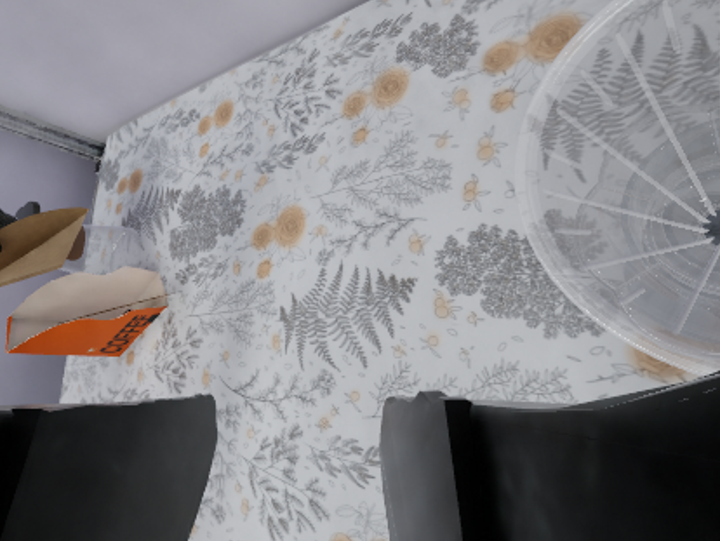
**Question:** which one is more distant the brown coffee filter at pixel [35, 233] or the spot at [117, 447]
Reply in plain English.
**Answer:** Of the two, the brown coffee filter at pixel [35, 233] and the spot at [117, 447], the farther is the brown coffee filter at pixel [35, 233].

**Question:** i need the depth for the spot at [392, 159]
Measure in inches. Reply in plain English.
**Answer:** Looking through the camera, the spot at [392, 159] is about 15.9 inches away.

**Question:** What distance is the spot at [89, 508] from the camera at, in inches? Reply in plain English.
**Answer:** The spot at [89, 508] lies at roughly 1.7 inches from the camera.

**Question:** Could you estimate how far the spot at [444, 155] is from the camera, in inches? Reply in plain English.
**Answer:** Looking through the camera, the spot at [444, 155] is about 14.8 inches away.

